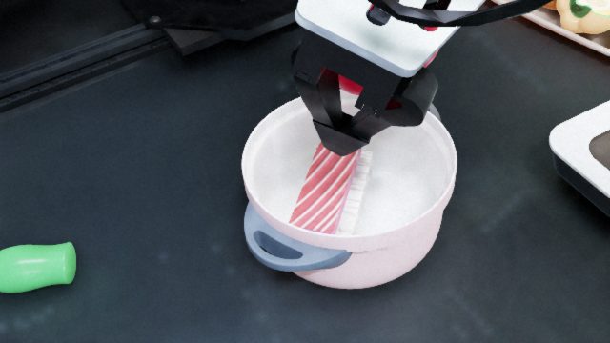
> Camera distance of point (x=338, y=46), in m?
0.197
> Straight-line distance, point (x=262, y=291) to the white block at (x=352, y=226), in m?
0.062
> Point (x=464, y=2) or the white block at (x=352, y=226), farther from camera?
white block at (x=352, y=226)
> What distance separates point (x=262, y=291) from the camera, in m?
0.364
> Say the depth of point (x=211, y=298). Report lengths in m.
0.363
> If you measured straight from point (x=338, y=46) to point (x=464, y=2) with a ruler, what would you get, in m?
0.049
> Find the depth of point (x=256, y=209). Report lengths in m.
0.336
